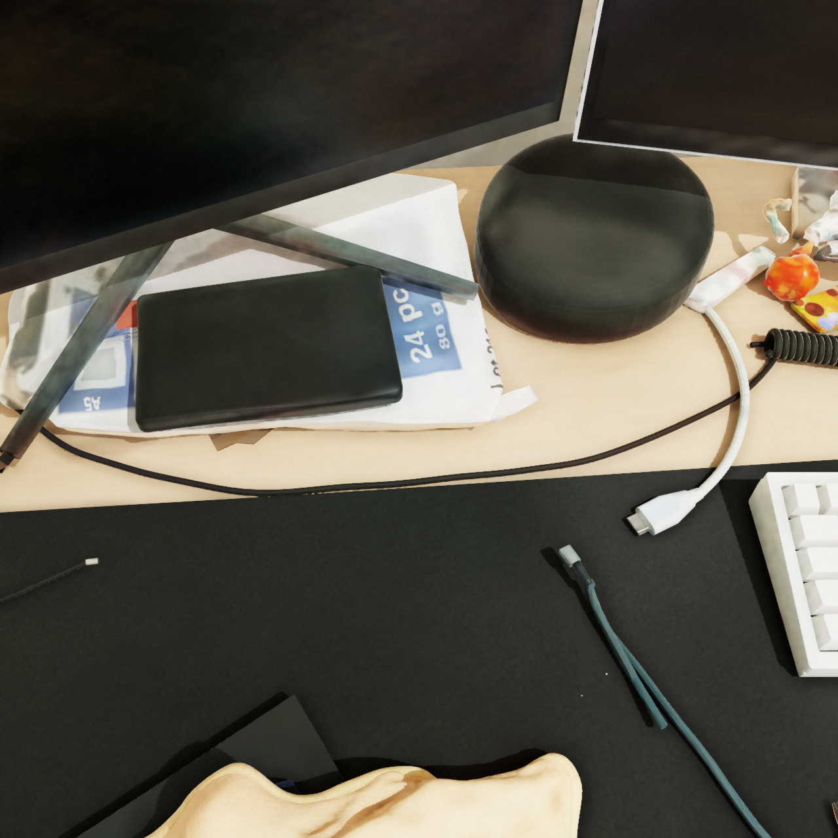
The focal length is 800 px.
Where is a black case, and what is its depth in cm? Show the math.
Position in the image: (549, 212)
Edges: (477, 220), (704, 265)
Span in the image = √((704 − 477)² + (265 − 220)²) = 231 px
Actual span ≈ 17.0 cm
Distance = focal length × actual span / span in the image = 800 × 17.0 / 231 = 58.9 cm
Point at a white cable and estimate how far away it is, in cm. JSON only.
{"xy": [666, 517], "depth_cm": 49.2}
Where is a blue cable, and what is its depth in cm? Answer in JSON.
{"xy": [622, 653], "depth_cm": 44.1}
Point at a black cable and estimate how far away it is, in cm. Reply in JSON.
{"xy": [496, 472], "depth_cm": 51.9}
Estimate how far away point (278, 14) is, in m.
0.41
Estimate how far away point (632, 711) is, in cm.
43.1
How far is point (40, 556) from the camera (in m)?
0.48
